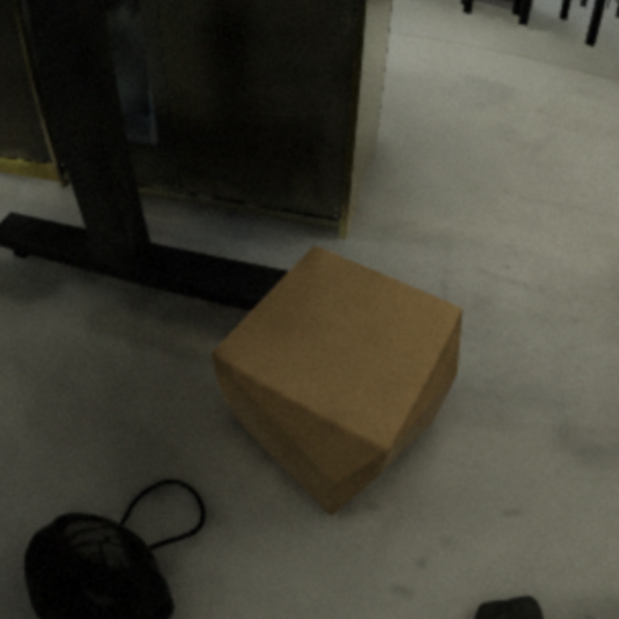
What's the as-the-crow-flies distance from the brown faceted cube at (344, 411) to the cabinet door at (244, 56)? (in millimeters) Answer: 508 mm
Estimate how far from the lens the cabinet door at (244, 56) is. (in millimeters) Answer: 596 mm
Along the viewing direction, how far away is the brown faceted cube at (344, 411)? (in millimeters) Answer: 379 mm
